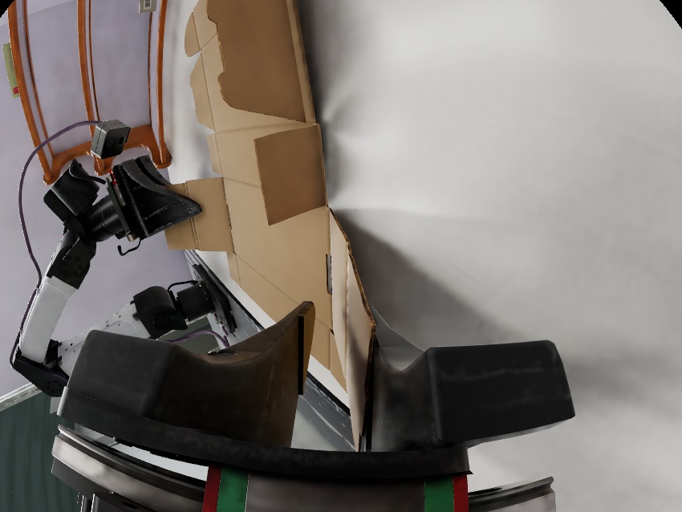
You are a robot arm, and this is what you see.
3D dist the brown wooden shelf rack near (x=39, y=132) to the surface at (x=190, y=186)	0.470 m
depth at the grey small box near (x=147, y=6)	0.290 m
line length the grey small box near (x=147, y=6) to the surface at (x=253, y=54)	0.491 m
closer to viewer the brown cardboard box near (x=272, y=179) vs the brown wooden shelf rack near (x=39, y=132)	the brown cardboard box
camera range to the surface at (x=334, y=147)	0.148 m
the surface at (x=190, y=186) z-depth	0.297 m
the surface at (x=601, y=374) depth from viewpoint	0.071 m
